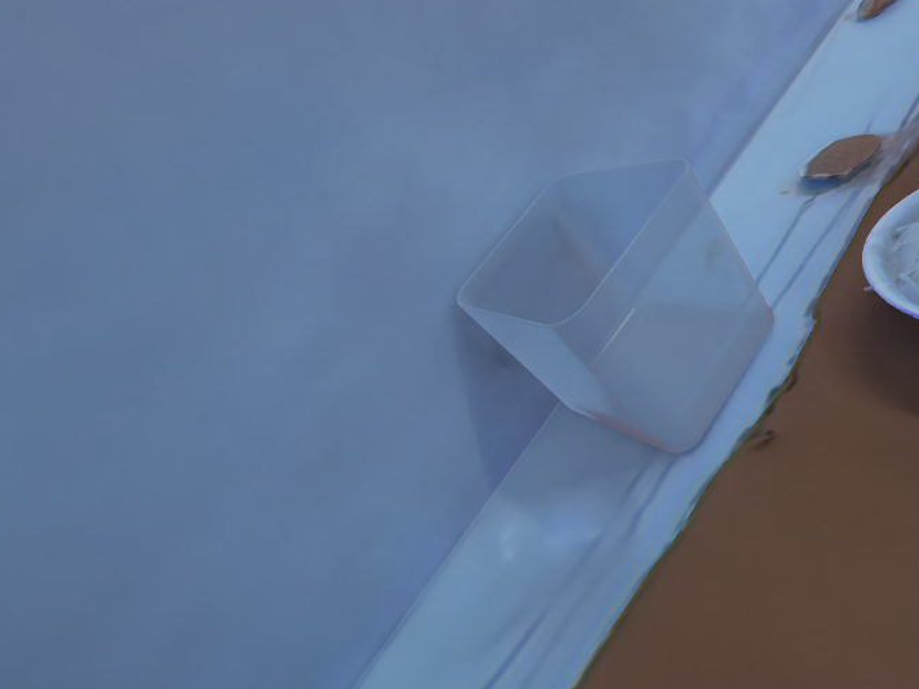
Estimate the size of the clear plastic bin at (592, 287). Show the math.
Real span ≈ 18.4 cm
Edges: (536, 199), (735, 384)
Apparent span = √((735 - 536)² + (384 - 199)²) = 272 px
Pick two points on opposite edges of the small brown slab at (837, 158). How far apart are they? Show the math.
Real span ≈ 6.1 cm
Edges: (808, 178), (875, 134)
Apparent span = √((875 - 808)² + (178 - 134)²) = 80 px
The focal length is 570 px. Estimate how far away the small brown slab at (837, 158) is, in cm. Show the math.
Depth = focal length · real span / apparent span = 570 · 6.1 / 80 = 43.5 cm
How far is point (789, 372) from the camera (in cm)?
33.4
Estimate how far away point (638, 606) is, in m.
0.293
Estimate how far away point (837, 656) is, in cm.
23.1
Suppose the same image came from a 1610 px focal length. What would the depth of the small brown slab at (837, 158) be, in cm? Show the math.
Depth = focal length · real span / apparent span = 1610 · 6.1 / 80 = 122.8 cm
